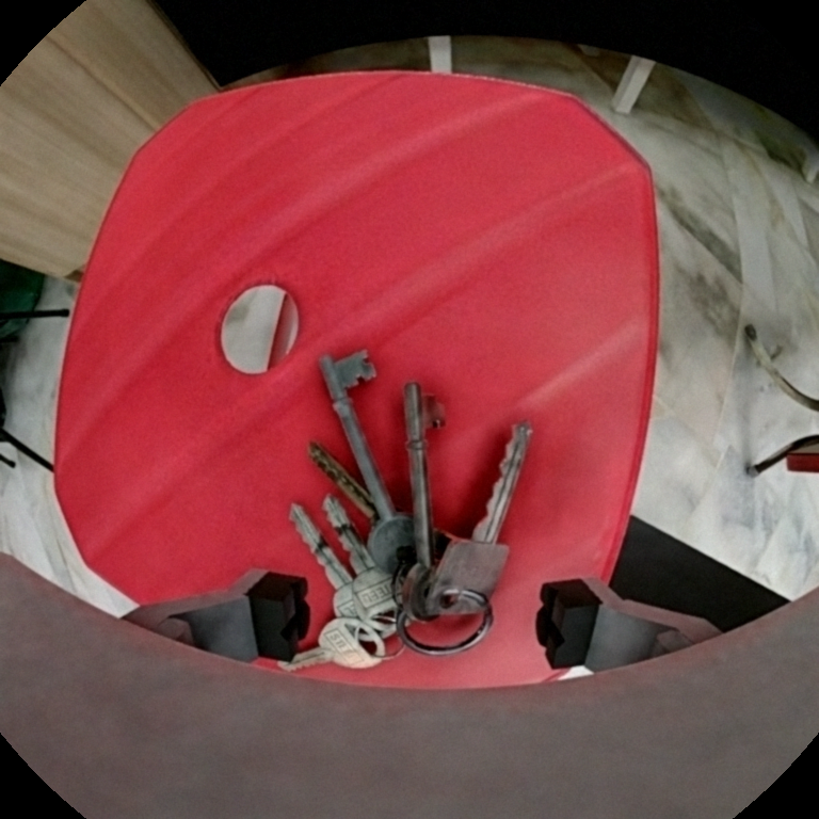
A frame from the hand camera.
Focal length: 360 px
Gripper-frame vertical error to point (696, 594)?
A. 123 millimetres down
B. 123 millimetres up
A
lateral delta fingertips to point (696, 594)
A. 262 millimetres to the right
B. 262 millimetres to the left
A
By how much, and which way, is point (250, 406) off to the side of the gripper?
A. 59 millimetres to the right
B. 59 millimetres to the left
B
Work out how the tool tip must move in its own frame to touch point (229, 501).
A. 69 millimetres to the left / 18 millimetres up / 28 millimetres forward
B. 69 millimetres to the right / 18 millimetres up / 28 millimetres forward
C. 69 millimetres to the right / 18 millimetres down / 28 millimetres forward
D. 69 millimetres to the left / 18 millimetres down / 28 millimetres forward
A
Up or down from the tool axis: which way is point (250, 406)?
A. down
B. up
B
